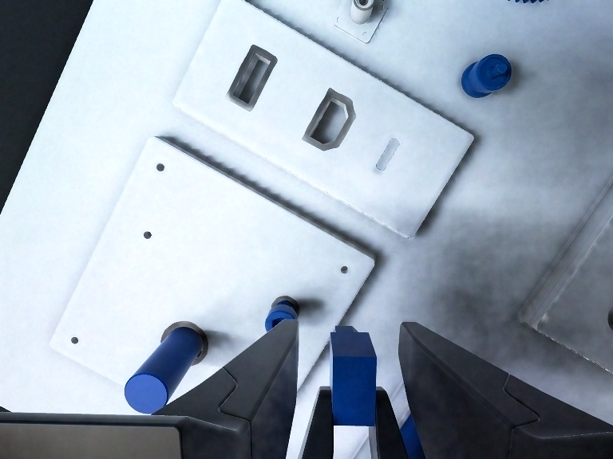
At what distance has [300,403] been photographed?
19.4 cm

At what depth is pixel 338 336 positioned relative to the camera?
0.12 meters

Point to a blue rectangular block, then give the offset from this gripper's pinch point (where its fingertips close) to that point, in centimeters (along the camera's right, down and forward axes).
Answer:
[347, 358], offset (0.0, 0.5, 0.0)

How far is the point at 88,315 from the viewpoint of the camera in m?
0.18

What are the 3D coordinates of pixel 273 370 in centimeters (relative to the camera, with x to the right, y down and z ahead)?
(-0.6, 2.6, 7.3)

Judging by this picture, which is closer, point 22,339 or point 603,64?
point 603,64

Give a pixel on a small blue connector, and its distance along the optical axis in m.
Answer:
(500, 74), 0.155 m

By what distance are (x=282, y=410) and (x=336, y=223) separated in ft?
0.36

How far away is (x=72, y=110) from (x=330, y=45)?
0.12 m

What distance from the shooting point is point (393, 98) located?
162 millimetres

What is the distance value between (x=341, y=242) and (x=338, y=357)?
0.07 meters

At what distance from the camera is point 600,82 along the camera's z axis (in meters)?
0.17

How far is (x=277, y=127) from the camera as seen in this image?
0.17 metres

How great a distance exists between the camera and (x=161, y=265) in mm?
176

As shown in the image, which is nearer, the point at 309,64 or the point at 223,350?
the point at 309,64

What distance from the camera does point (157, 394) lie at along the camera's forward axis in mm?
141

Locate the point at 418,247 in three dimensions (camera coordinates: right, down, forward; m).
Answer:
(0.051, 0.008, 0.180)

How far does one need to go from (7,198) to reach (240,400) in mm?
179
